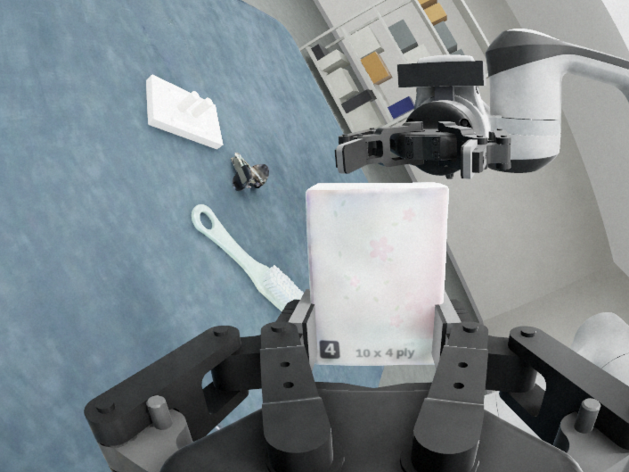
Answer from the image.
Input: how far is the small rectangular pack at 370,282 from the white rectangular plate at 188,122 in real life
Answer in mm.
Output: 299 mm
Input: How far is point 205,227 from me, looking through this camera, in mm?
Output: 335 mm
Input: Length of the straight line joining point 441,377 and point 566,361, in mm?
Output: 39 mm
Input: Distance of the small rectangular pack at 370,282 from the lens, in mm?
Output: 132 mm
Input: Distance, point 76,244 to point 205,227, in mm?
Output: 138 mm
Input: Is the camera closer to the white rectangular plate at 188,122 than to point 69,436? True or false?
Output: False
Input: depth from camera for point 21,423
Answer in mm.
Output: 134 mm
Input: Range to point 76,244, in mm?
Output: 213 mm
